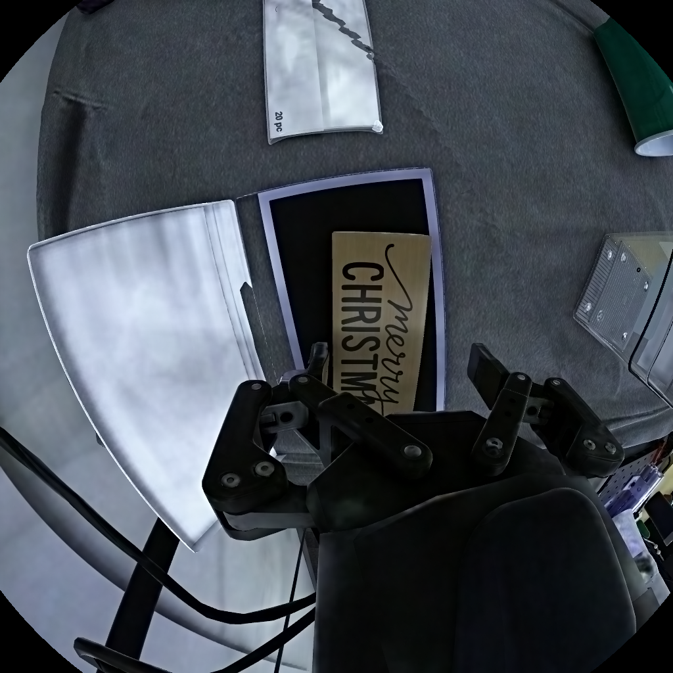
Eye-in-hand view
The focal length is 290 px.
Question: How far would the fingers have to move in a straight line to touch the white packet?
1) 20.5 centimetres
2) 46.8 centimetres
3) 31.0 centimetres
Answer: 1

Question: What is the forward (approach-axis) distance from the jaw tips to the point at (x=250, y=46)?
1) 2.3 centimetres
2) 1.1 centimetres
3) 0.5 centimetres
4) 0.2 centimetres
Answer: 1

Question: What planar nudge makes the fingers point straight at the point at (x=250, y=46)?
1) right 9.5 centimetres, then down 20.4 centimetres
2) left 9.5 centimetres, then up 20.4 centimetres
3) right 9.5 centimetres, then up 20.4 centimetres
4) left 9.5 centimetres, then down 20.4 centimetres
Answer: 2

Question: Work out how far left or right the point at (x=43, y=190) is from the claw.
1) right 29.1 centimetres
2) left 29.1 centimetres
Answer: 2

